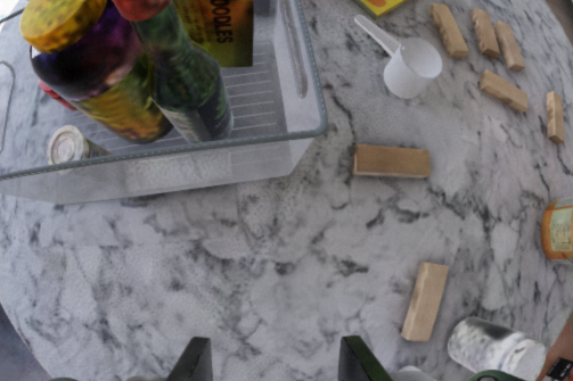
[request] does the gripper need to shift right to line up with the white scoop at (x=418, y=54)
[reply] Yes
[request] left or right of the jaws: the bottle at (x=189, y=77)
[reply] Left
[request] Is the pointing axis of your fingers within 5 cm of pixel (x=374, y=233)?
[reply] No
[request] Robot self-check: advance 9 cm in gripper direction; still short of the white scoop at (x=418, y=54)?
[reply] Yes
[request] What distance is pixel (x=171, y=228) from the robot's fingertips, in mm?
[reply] 182 mm
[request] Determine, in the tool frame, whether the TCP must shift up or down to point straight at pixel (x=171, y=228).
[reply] Up
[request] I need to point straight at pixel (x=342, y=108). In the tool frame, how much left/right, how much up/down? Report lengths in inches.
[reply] 2.7 in to the right and 5.9 in up
